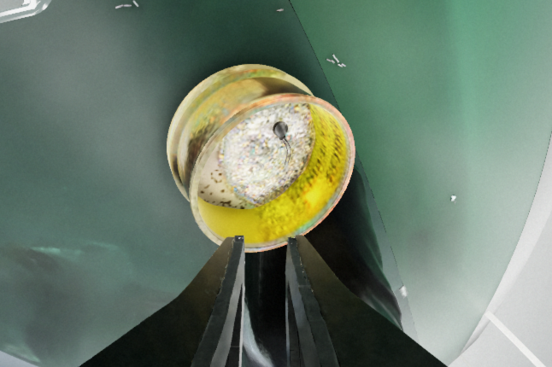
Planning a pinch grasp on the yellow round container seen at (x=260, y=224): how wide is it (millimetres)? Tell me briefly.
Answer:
I'd say 92 millimeters.
